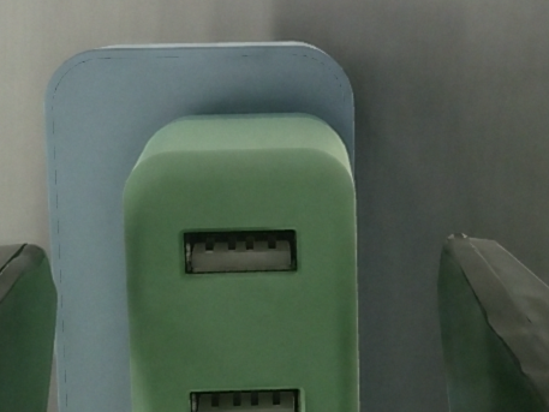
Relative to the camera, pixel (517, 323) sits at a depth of 11 centimetres.
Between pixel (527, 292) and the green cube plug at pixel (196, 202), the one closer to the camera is pixel (527, 292).
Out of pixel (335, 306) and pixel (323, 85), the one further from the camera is pixel (323, 85).
